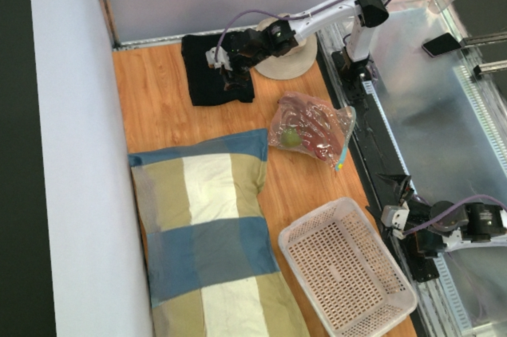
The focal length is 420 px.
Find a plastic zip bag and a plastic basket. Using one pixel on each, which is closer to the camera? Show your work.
Plastic zip bag: pixel (297, 118), depth: about 131.2 cm
Plastic basket: pixel (398, 300), depth: about 117.1 cm
Comparison: 117.1 < 131.2
Answer: plastic basket
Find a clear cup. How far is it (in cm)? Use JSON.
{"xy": [441, 1], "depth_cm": 159.2}
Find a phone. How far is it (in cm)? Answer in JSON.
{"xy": [437, 49], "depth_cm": 158.1}
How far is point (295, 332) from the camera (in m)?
1.06
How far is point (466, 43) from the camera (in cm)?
158.4
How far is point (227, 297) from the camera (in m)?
1.02
